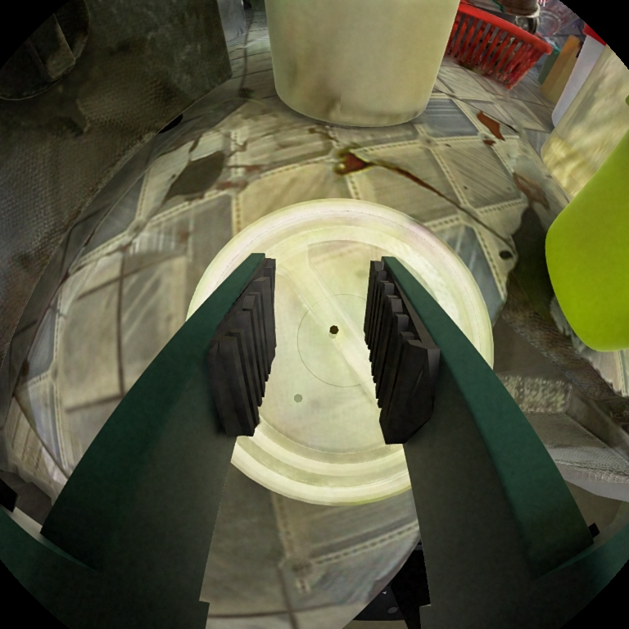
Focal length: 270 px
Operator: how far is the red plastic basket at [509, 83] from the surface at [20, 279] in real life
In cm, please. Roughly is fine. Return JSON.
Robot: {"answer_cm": 50}
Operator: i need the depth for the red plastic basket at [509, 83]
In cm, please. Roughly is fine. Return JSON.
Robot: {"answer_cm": 19}
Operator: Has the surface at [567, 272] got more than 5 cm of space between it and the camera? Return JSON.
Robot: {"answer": true}
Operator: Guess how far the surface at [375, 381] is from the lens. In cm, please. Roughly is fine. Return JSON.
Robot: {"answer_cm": 6}
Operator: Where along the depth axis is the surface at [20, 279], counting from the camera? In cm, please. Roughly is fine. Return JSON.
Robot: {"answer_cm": 9}
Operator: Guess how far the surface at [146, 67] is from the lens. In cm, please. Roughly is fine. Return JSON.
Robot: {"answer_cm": 9}
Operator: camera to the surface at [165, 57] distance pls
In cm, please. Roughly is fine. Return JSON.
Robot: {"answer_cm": 9}
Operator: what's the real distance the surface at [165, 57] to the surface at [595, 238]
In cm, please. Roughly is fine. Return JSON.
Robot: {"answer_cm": 25}
